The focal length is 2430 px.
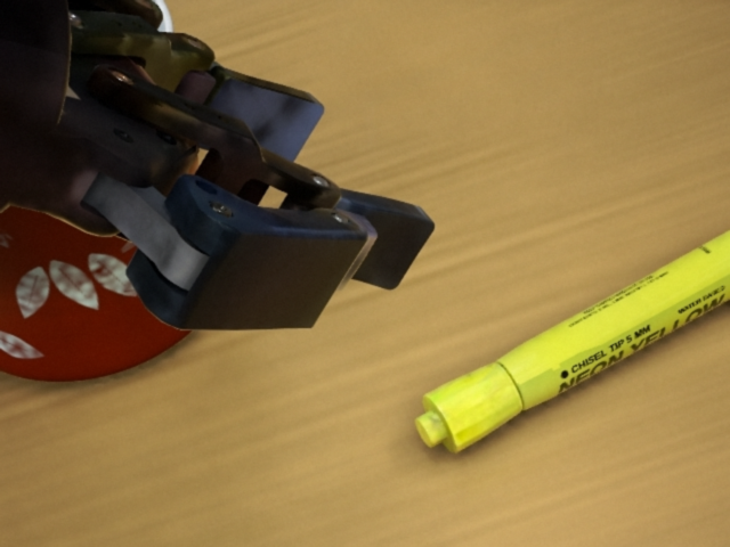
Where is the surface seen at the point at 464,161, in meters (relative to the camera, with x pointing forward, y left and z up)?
(0.769, -0.032, 0.036)

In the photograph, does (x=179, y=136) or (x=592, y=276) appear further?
(x=592, y=276)

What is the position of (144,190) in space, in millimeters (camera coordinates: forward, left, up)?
(530, 48, 18)

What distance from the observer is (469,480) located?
684 millimetres

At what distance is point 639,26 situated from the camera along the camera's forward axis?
79.8cm

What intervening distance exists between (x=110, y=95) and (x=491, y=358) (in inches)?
8.06

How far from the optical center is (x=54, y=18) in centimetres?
51.4

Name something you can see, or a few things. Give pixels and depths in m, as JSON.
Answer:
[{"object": "yellow marker", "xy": [682, 302], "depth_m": 0.696}]

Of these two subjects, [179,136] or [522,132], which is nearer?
[179,136]

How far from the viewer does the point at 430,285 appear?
0.736m

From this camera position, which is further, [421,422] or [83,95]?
[421,422]

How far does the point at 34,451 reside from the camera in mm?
717

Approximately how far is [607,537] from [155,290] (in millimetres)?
193

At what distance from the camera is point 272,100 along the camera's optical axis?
24.81 inches

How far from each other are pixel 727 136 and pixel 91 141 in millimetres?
292

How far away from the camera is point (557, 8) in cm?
81.1

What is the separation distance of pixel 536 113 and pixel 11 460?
20.2 centimetres

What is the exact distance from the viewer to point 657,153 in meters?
0.758
